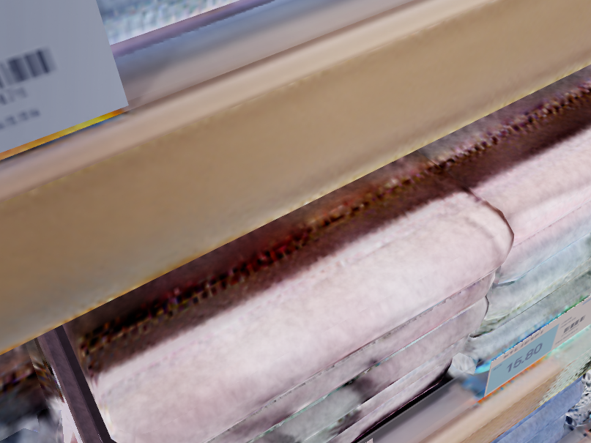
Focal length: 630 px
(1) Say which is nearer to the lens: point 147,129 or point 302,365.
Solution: point 147,129
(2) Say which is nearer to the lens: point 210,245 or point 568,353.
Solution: point 210,245
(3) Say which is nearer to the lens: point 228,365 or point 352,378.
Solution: point 228,365
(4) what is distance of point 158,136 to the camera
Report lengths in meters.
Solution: 0.125
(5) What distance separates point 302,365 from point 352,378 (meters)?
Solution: 0.047
